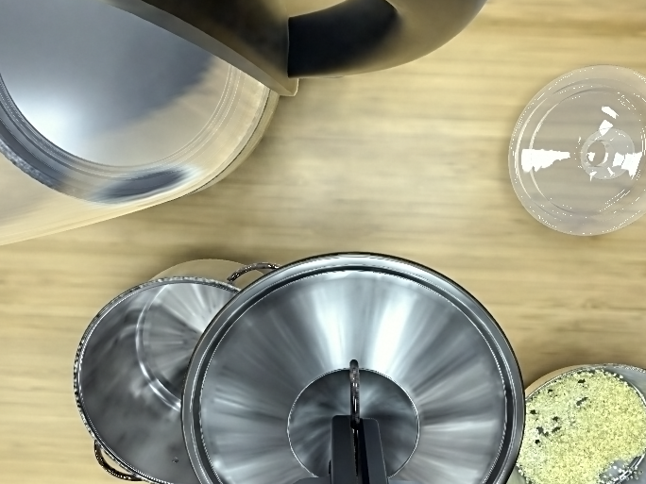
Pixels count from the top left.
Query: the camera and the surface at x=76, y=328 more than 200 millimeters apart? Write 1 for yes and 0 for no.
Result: 1
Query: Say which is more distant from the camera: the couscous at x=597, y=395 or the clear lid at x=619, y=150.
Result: The couscous sits farther back.
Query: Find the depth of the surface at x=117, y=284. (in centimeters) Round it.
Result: 28 centimeters or so.
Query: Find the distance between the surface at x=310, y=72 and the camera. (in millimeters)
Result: Roughly 197 millimeters from the viewpoint.
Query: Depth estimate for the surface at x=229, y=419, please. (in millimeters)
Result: Close to 163 millimeters.
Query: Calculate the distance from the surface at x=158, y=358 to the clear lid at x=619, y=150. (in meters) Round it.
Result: Looks like 0.29 meters.
